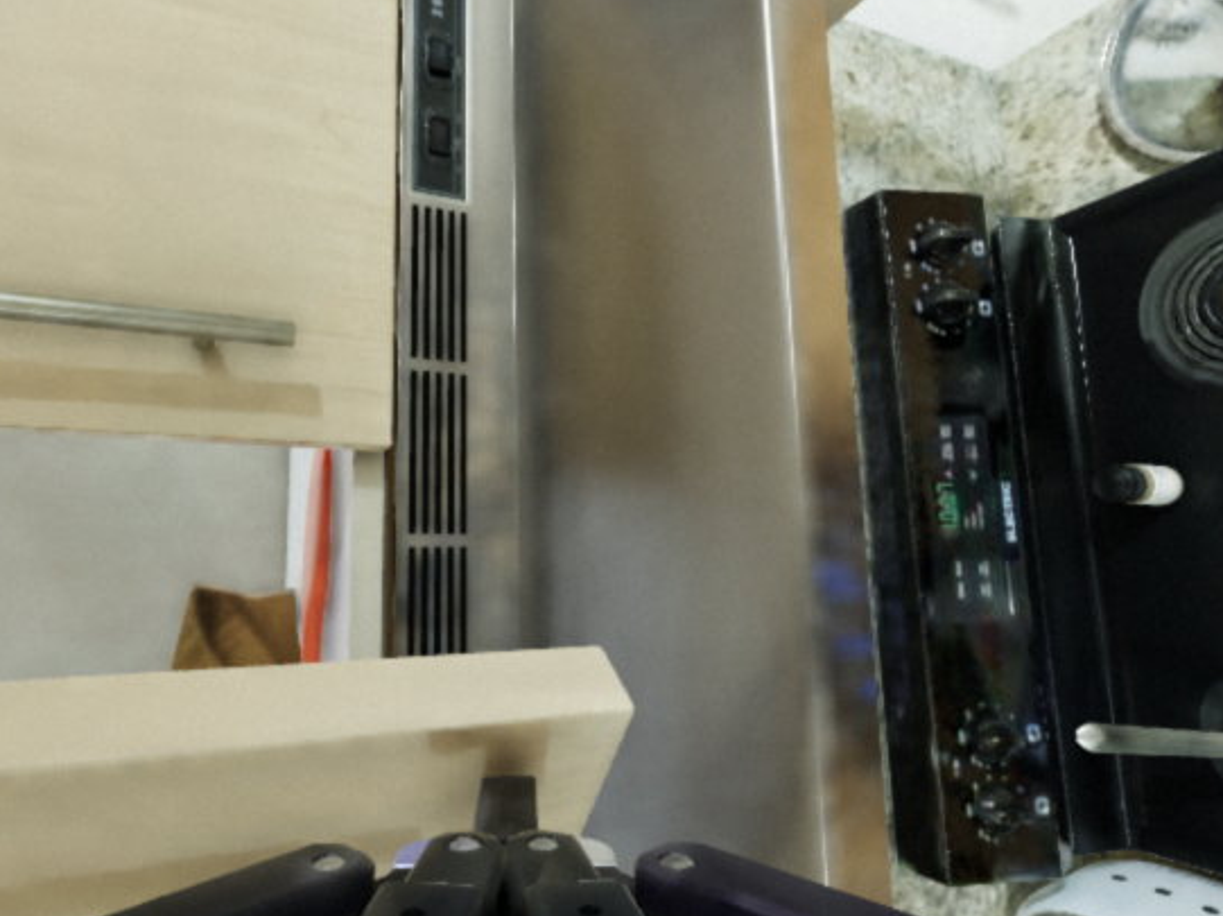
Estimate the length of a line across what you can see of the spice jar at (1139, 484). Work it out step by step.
Real span ≈ 10.0 cm
Edges: (1091, 484), (1184, 484)
Span in the image = 1184 − 1091 = 93 px
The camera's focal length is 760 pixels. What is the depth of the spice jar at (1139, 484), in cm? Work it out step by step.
Depth = focal length × real span ÷ span in the image = 760 × 10.0 ÷ 93 = 81.7 cm
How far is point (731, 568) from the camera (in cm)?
30.4
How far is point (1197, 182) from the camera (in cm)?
82.3
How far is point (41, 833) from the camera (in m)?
0.123
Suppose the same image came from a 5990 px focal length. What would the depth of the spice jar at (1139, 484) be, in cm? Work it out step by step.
Depth = focal length × real span ÷ span in the image = 5990 × 10.0 ÷ 93 = 644.1 cm
